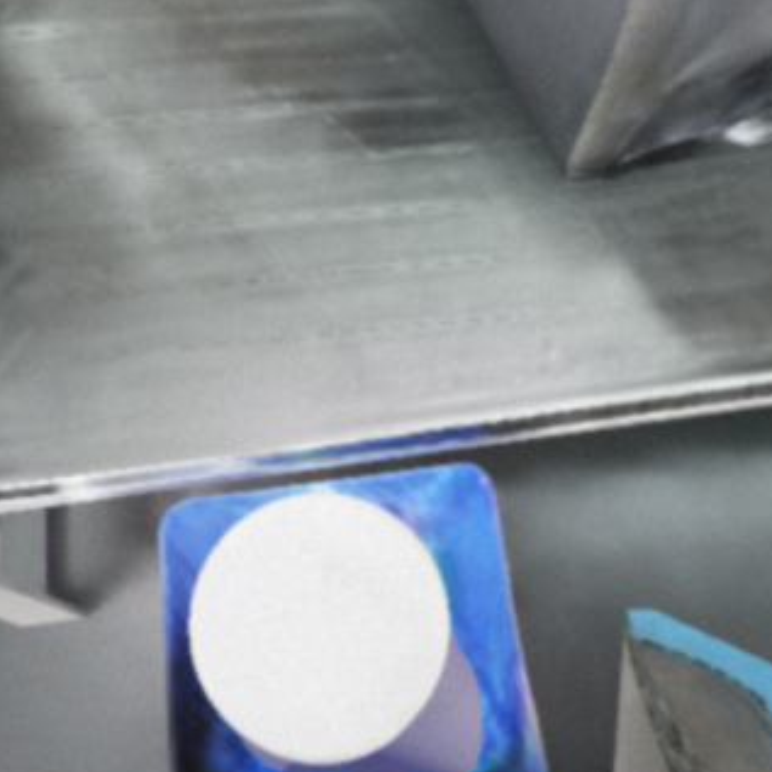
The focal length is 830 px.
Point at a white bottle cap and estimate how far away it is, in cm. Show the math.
Position in the image: (364, 610)
Edge pixels: (226, 720), (413, 533)
Size in the image = √((413 − 226)² + (720 − 533)²) = 264 px
True size ≈ 3.8 cm
Distance = focal length × true size / size in the image = 830 × 3.8 / 264 = 11.9 cm
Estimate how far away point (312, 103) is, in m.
0.201
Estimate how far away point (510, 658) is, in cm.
16.3
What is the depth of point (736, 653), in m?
0.094
